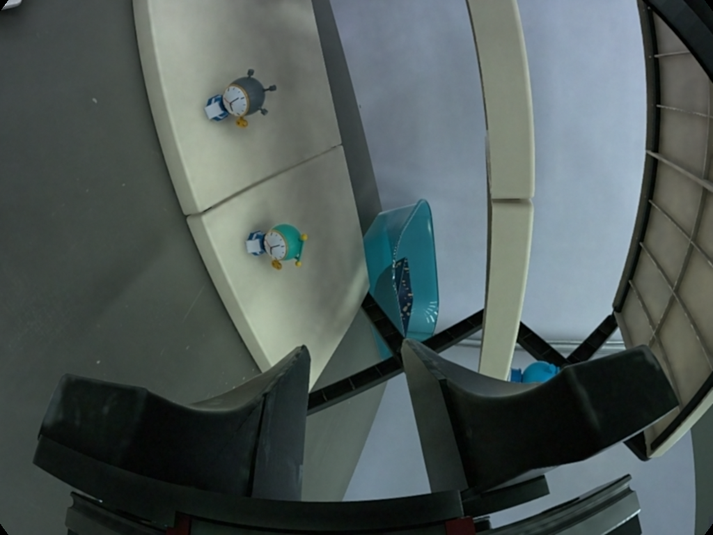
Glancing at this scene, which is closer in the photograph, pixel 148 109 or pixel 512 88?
pixel 512 88

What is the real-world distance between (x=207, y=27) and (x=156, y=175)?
12.6 cm

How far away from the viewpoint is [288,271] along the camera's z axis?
292 mm

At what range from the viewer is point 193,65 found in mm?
165

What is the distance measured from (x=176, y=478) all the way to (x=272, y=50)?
326 millimetres

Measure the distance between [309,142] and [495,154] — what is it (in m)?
0.251

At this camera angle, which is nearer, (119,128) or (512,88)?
(512,88)

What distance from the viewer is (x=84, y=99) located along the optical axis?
0.114m

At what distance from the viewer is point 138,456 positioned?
2.7cm

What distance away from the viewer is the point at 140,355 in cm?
17.1

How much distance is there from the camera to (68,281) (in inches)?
4.84

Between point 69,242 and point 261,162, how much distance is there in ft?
0.563

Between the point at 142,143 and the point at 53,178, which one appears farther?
the point at 142,143

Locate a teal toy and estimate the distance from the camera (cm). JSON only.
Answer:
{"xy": [276, 245], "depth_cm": 21.8}

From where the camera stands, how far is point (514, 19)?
0.073 meters

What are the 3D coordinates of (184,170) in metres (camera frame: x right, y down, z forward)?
(-0.118, -0.067, 0.178)

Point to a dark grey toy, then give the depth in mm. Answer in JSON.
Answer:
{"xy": [235, 97], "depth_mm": 166}

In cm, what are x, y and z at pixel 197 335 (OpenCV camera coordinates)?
(-13.1, 5.6, 22.1)

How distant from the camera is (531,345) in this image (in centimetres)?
33.4
